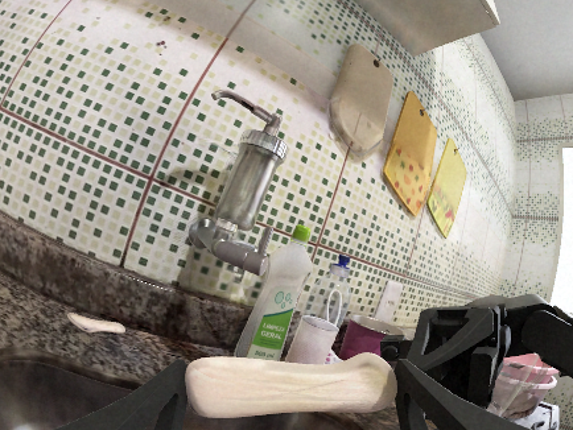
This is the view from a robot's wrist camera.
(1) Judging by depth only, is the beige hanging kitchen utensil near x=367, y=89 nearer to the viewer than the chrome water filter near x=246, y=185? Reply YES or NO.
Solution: NO.
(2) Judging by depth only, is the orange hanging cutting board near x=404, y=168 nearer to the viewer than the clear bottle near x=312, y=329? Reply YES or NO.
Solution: NO.
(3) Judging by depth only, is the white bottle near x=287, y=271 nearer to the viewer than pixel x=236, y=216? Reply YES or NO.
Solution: NO.
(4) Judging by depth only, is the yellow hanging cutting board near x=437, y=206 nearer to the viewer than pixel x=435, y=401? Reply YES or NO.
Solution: NO.
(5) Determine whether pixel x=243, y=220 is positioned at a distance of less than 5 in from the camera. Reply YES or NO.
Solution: NO.
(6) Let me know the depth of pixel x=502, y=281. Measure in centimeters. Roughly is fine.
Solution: 117 cm from the camera.
